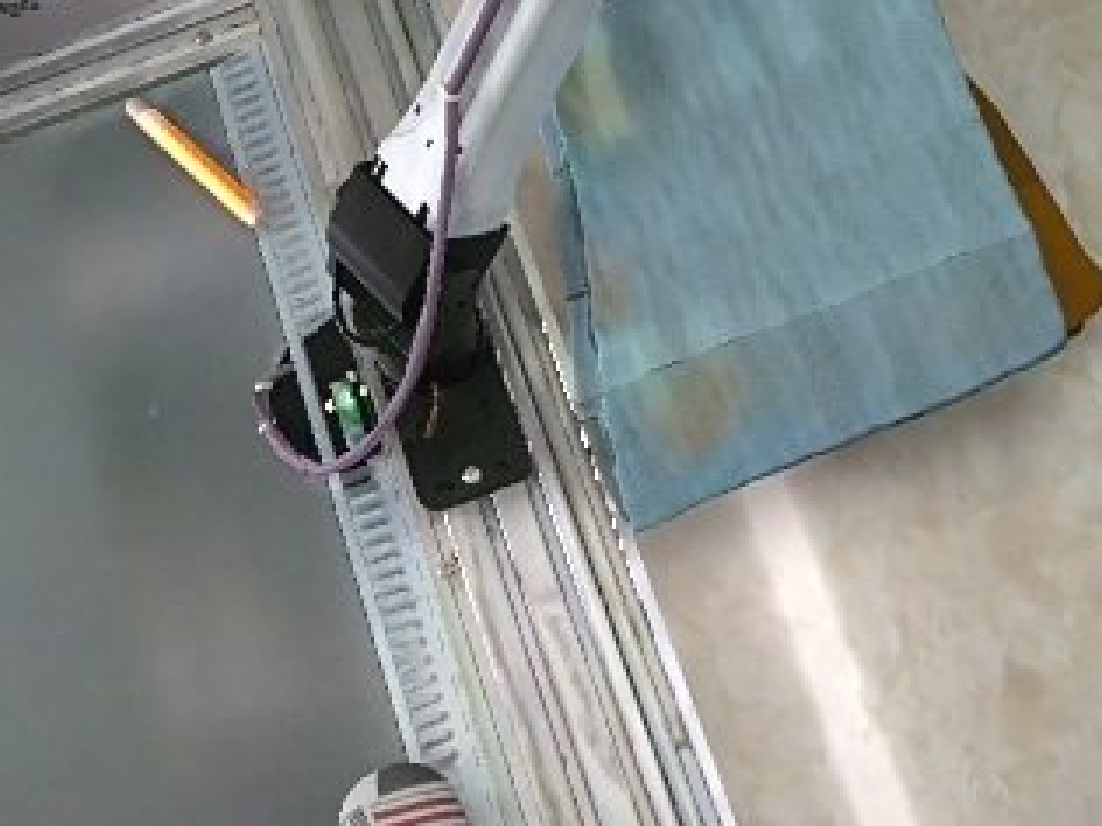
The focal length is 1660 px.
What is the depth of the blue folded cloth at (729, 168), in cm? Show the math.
True span ≈ 23.7 cm
Edge pixels: (557, 238), (965, 73)
Apparent span = √((965 - 557)² + (238 - 73)²) = 440 px
Depth = focal length · true span / apparent span = 1660 · 23.7 / 440 = 89.4 cm
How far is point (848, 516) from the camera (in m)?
0.918
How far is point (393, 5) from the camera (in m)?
1.089
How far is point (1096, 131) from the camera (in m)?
0.962
